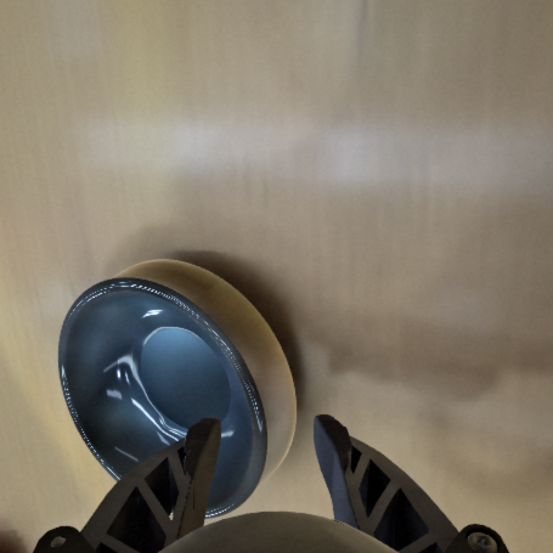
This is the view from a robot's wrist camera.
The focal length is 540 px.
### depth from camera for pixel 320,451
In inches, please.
6.2 in.

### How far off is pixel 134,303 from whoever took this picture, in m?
0.199 m.

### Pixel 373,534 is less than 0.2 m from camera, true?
Yep.

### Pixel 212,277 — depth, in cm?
18.2 cm.

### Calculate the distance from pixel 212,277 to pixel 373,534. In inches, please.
3.9 in.

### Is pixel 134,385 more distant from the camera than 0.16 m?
Yep.

